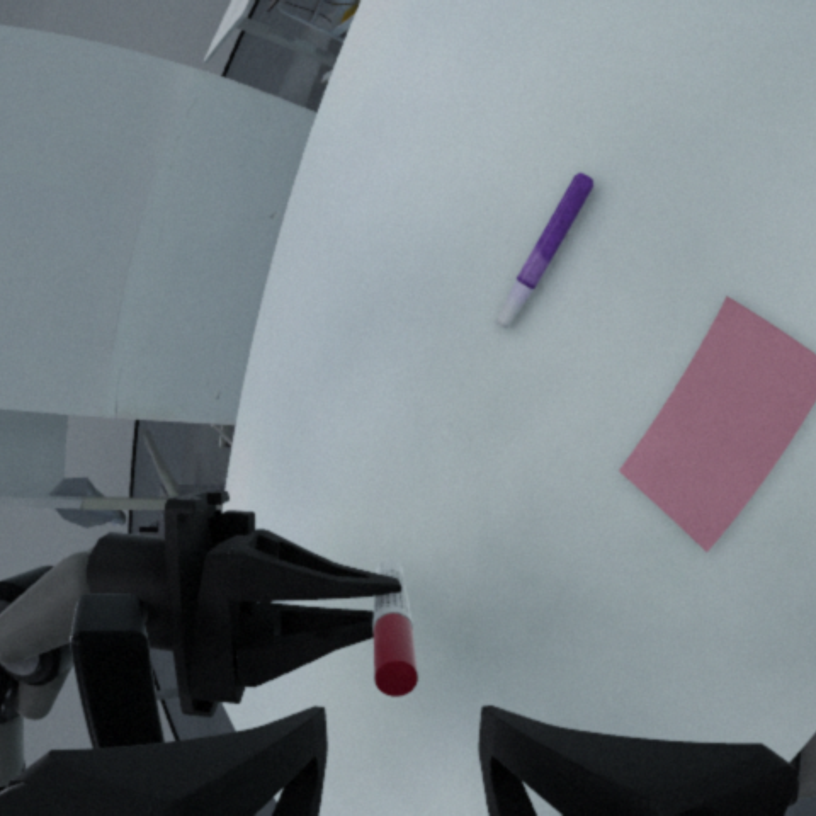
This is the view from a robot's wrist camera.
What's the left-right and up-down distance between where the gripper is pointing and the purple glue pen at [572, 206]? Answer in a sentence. Before approaching the purple glue pen at [572, 206], the arm must first move 11.8 cm right and 23.6 cm up.
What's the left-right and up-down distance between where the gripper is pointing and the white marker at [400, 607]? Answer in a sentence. Before approaching the white marker at [400, 607], the arm must first move 0.0 cm left and 0.5 cm up.
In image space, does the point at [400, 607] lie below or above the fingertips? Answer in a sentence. In the picture, the point at [400, 607] is above the fingertips.
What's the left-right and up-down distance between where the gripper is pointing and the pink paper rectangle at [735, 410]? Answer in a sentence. Before approaching the pink paper rectangle at [735, 410], the arm must first move 18.2 cm right and 8.9 cm up.
